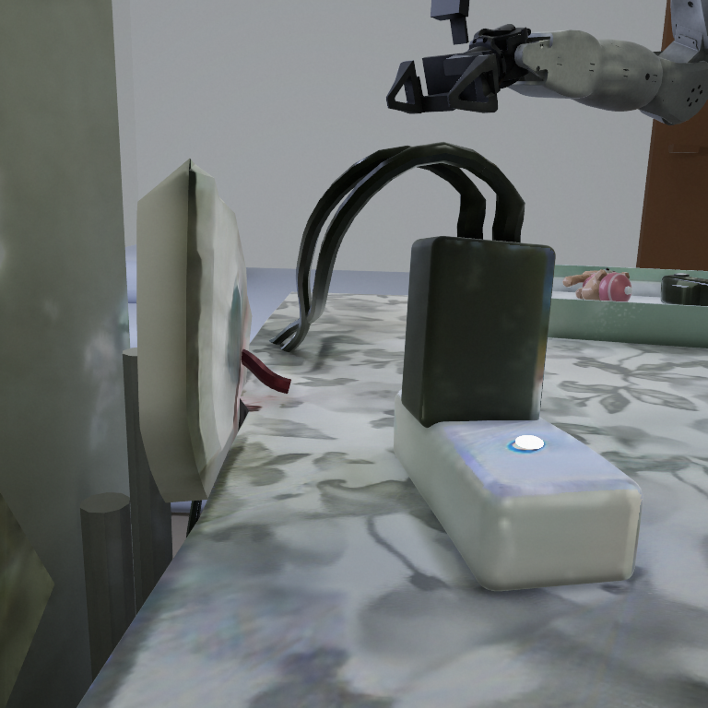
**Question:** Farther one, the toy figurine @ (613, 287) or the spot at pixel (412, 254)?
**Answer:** The toy figurine @ (613, 287).

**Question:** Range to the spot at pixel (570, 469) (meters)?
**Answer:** 0.214m.

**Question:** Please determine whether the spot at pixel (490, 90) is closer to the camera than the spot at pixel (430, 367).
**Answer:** Nope.

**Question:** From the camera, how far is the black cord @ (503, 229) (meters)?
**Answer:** 0.256m.

